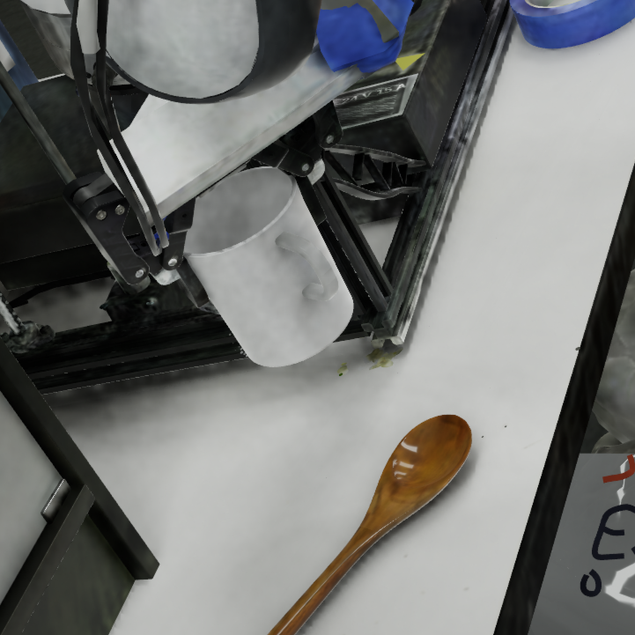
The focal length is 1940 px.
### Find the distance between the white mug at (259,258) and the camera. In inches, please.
38.7 inches

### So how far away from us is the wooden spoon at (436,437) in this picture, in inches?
42.3 inches

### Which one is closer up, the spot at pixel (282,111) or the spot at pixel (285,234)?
the spot at pixel (282,111)

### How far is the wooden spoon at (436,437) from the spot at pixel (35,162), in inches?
18.5 inches

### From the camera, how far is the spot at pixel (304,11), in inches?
28.4 inches

